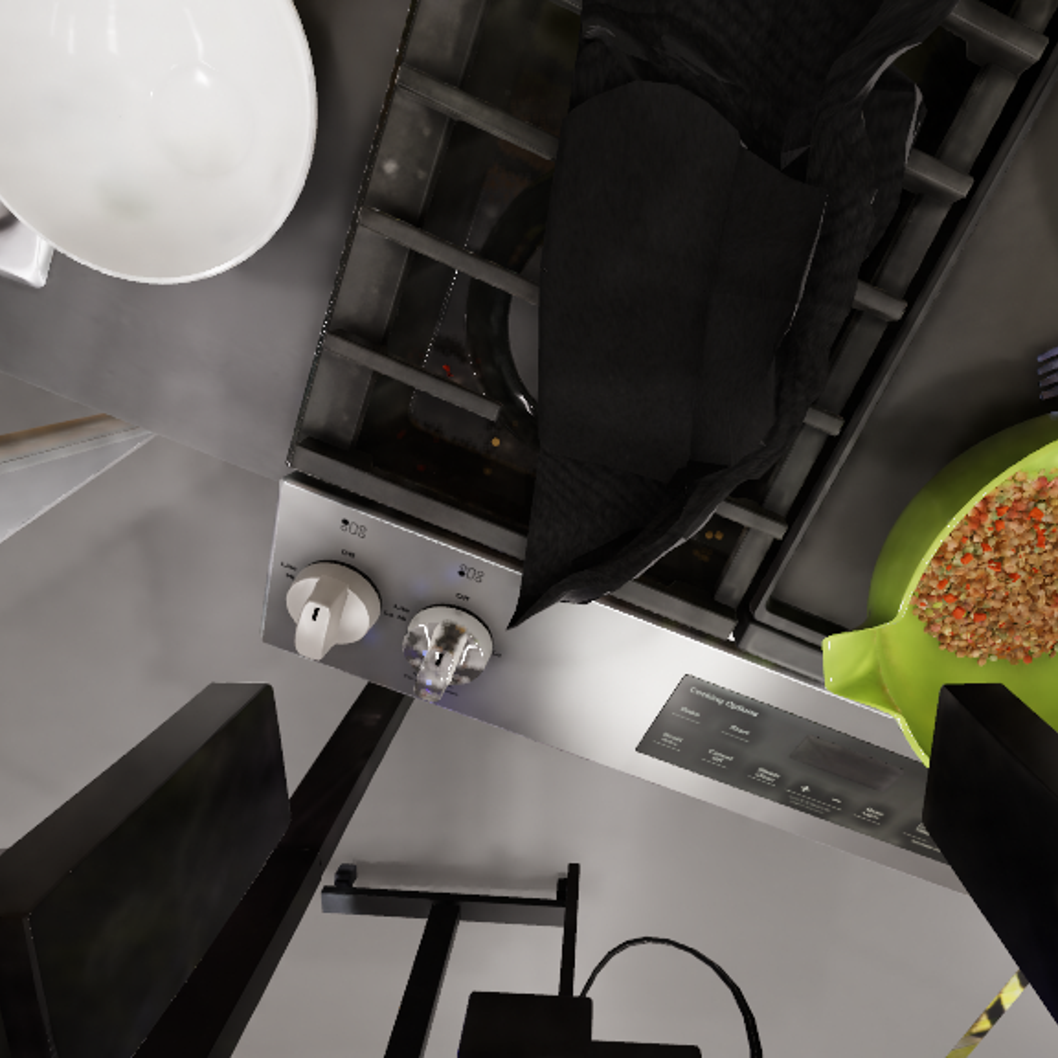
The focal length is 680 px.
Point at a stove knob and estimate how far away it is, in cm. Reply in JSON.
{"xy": [329, 594], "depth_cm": 37.1}
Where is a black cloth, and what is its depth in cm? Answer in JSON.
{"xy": [698, 270], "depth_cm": 28.2}
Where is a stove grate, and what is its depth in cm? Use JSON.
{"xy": [428, 78], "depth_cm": 28.7}
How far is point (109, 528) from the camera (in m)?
1.375
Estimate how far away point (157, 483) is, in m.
1.346
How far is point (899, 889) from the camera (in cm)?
162.4
